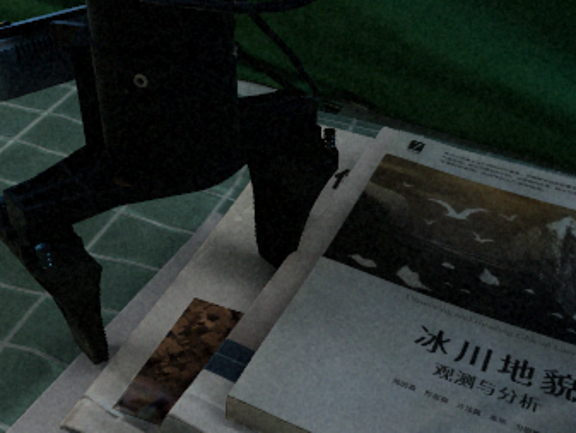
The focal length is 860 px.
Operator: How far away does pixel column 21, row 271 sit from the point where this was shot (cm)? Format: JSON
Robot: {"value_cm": 45.0}
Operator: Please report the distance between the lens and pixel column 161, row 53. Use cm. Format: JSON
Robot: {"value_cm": 32.1}
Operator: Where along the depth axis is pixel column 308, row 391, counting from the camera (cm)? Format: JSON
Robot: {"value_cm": 35.0}
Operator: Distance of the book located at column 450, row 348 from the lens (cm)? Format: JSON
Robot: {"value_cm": 37.9}
